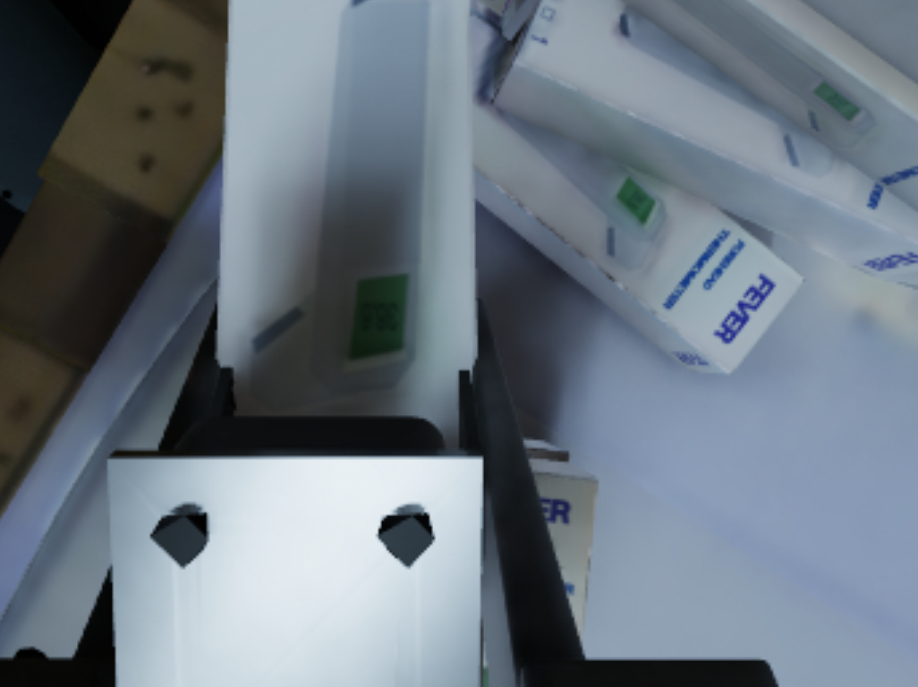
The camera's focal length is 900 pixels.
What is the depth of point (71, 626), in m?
0.344
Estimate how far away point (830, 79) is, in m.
0.251
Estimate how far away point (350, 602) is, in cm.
6.6
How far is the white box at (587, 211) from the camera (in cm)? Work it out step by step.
Physical size: about 4.7 cm
Edge pixels: (550, 258), (625, 164)
Apparent size = sqrt((625 - 550)^2 + (258 - 164)^2) = 120 px
Distance = focal length * physical size / apparent size = 900 * 4.7 / 120 = 35.2 cm
